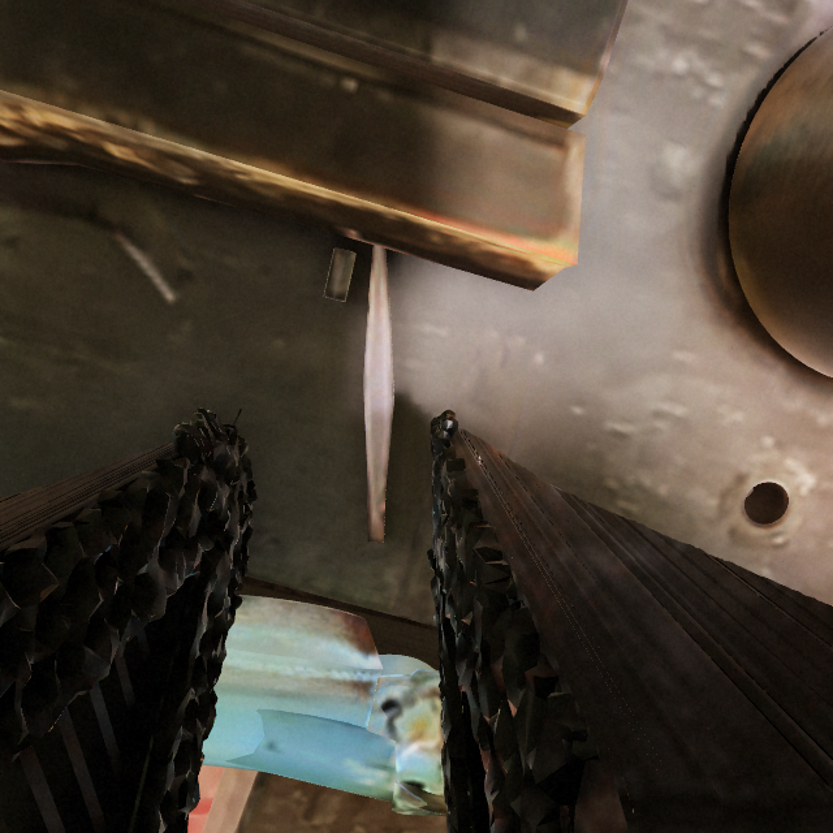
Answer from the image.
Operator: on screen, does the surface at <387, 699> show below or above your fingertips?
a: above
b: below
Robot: b
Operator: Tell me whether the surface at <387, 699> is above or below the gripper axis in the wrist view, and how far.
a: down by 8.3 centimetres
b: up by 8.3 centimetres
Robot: a
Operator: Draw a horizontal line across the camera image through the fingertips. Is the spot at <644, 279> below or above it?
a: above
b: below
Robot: a
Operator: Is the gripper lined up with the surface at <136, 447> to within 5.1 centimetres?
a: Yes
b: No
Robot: a
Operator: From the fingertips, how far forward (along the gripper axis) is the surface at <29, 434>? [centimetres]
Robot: 2.2 centimetres
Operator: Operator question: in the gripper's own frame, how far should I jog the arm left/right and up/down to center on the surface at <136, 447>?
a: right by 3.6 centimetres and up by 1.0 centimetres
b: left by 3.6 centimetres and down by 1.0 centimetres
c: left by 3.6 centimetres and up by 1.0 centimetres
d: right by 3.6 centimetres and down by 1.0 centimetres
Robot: b
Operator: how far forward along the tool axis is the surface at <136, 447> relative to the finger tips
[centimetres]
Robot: 2.2 centimetres
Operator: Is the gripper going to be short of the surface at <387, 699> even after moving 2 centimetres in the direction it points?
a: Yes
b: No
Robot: a
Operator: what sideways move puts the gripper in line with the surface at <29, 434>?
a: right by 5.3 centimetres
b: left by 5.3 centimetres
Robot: b
